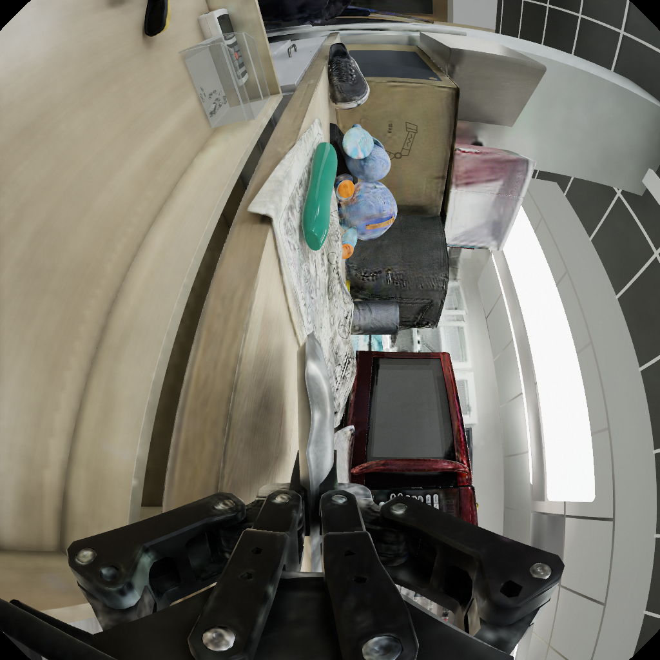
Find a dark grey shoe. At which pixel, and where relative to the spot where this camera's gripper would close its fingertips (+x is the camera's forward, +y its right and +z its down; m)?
[355, 91], offset (0.397, 0.062, -0.585)

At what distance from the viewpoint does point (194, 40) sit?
27.2cm

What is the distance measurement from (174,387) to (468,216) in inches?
40.74

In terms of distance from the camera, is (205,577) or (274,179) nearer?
(205,577)

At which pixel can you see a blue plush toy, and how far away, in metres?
[370,160], 0.561 metres

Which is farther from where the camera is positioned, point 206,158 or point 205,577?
point 206,158

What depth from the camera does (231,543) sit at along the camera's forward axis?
79mm

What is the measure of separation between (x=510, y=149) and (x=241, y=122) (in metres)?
1.57

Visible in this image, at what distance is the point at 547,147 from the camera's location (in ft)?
3.90

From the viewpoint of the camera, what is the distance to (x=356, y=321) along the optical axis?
2.816 feet

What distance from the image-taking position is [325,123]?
1.722ft

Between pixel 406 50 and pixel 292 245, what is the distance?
1.16m

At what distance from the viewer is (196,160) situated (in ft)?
1.12

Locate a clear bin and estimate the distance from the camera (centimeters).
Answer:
[216,67], 28.0 centimeters

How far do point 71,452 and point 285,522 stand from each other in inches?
8.71

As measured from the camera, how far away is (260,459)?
0.716ft

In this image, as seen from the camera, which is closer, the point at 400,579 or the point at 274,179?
the point at 400,579

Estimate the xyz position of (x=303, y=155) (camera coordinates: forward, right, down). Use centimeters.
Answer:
(33.6, -3.2, -21.6)

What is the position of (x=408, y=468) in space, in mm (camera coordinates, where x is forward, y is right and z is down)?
(497, 140, 248)

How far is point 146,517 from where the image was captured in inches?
13.10
